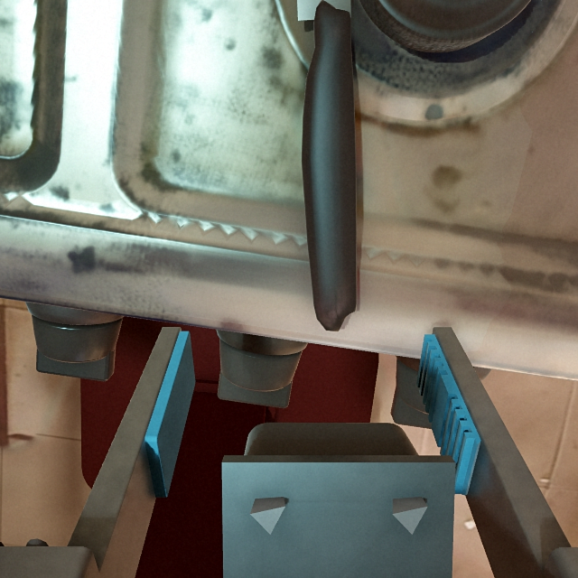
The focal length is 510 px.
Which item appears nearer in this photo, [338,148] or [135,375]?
[338,148]

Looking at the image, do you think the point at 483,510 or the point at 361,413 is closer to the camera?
the point at 483,510

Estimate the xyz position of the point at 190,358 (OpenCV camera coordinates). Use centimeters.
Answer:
(-3.2, 2.2, 16.3)

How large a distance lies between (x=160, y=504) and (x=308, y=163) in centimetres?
53.3

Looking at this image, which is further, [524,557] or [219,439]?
[219,439]

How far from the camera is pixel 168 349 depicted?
0.152 metres

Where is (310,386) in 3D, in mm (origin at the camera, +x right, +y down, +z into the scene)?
(37, 171, 892)

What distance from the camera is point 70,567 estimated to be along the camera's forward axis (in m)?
0.086

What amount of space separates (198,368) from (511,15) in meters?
0.786

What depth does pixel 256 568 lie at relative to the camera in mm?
60

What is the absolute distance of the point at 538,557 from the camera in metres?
0.095

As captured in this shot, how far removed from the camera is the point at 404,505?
5.8 centimetres

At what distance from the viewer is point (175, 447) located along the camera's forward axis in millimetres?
142

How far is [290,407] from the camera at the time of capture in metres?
0.902

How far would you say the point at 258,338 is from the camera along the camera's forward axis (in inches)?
9.43

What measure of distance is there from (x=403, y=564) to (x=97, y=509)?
0.069 meters
